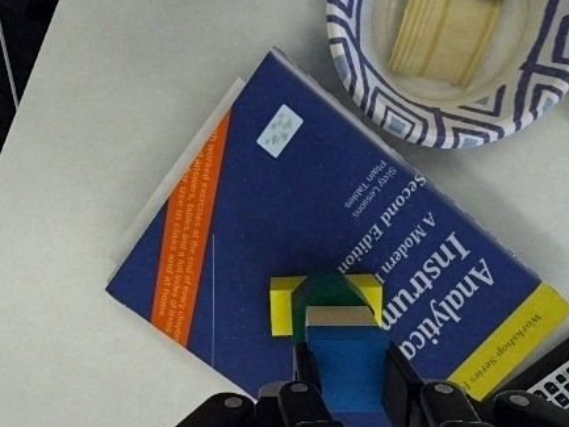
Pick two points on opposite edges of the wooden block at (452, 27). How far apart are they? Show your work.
Actual span ≈ 5.6 cm
Edges: (400, 14), (491, 38)
Span in pixels = √((491 − 400)² + (38 − 14)²) = 94 px
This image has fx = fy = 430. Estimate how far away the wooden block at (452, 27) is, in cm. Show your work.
Distance = focal length × actual span ÷ span in pixels = 430 × 5.6 ÷ 94 = 25.6 cm
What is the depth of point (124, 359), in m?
0.35
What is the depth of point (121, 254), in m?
0.28
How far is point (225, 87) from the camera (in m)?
0.28
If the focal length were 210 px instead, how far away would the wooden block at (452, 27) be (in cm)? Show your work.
Distance = focal length × actual span ÷ span in pixels = 210 × 5.6 ÷ 94 = 12.5 cm
